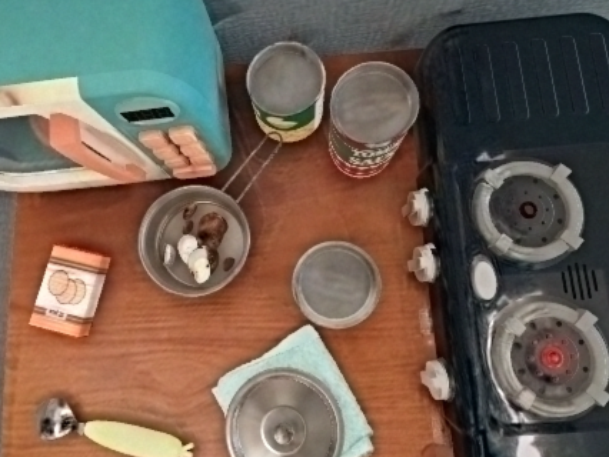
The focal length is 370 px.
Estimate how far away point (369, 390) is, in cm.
32.1
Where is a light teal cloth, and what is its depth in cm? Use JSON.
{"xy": [308, 346], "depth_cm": 32.2}
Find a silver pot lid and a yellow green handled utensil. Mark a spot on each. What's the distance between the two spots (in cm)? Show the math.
Silver pot lid: pixel (293, 416), depth ≈ 31.1 cm
Yellow green handled utensil: pixel (150, 442), depth ≈ 30.5 cm
Offset in the image plane ≈ 11.9 cm
Depth offset = 31.1 − 30.5 = 0.6 cm
Distance = √(offset in the image plane² + depth offset²) = √(11.9² + 0.6²) = 11.9 cm
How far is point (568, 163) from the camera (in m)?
0.299
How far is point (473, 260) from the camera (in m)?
0.292
